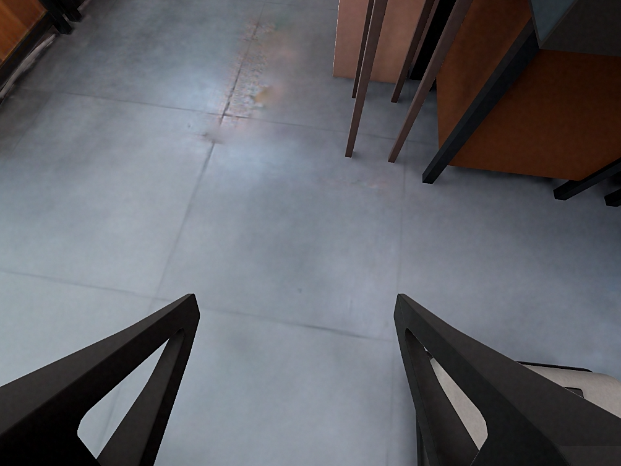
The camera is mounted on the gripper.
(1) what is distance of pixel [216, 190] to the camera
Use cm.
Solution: 104.9 cm
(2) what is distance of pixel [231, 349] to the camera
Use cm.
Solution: 85.0 cm
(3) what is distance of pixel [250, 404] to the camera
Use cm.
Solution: 79.7 cm
